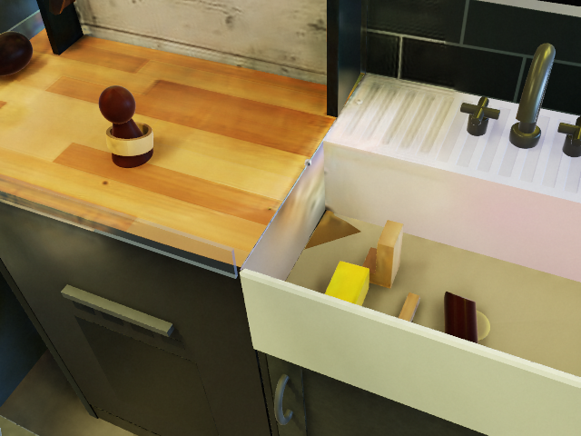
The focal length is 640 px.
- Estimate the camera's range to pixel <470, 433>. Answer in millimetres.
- Pixel <470, 433> appears at a camera distance of 544 mm.
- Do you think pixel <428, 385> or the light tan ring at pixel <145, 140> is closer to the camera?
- For pixel <428, 385> versus the light tan ring at pixel <145, 140>, closer to the camera is pixel <428, 385>.
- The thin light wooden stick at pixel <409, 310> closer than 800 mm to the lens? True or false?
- true
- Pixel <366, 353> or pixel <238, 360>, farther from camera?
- Measured from the camera, the farther of pixel <366, 353> and pixel <238, 360> is pixel <238, 360>.
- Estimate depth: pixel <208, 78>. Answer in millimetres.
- Pixel <208, 78> lies at roughly 670 mm from the camera.
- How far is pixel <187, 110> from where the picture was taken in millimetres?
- Pixel <187, 110> sits 633 mm from the camera.
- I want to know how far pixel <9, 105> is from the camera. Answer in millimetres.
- Pixel <9, 105> appears at a camera distance of 657 mm.
